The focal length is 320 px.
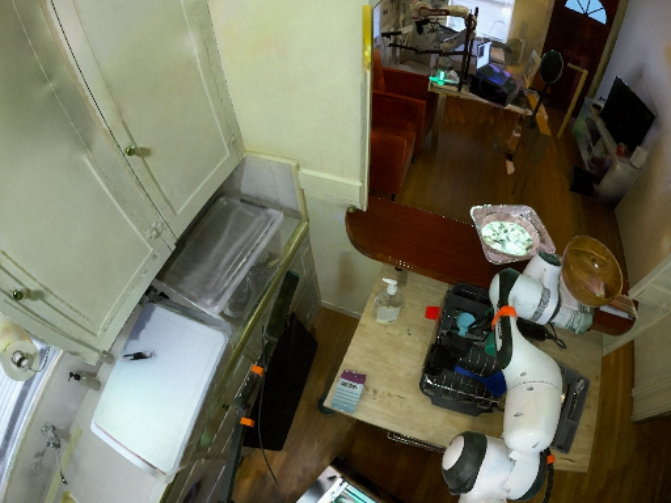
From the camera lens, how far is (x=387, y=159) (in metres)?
2.262

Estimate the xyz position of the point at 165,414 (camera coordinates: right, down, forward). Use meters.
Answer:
(-0.544, 0.523, 0.820)

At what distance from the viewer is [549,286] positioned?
60.9 centimetres

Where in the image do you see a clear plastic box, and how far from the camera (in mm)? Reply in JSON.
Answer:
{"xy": [262, 271], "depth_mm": 1135}

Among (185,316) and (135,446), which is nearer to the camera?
(135,446)

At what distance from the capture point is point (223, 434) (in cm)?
117.4

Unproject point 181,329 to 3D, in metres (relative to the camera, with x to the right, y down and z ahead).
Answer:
(-0.537, 0.272, 0.991)

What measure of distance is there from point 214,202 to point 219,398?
2.523 feet

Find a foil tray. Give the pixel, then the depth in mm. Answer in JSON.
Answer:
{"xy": [524, 242], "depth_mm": 1050}

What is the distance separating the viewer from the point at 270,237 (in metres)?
1.056

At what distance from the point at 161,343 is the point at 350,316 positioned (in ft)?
4.470

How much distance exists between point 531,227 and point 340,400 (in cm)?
95.7

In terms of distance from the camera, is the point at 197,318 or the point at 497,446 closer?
the point at 497,446

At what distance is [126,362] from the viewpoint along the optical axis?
36.06 inches

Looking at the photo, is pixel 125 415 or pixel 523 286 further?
pixel 125 415

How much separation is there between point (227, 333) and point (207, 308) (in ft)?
0.541

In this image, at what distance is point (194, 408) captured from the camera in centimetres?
83.4

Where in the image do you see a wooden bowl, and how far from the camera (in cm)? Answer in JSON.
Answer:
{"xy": [600, 279], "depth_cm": 93.2}

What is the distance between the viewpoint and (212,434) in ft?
3.534

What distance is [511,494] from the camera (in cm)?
37.7
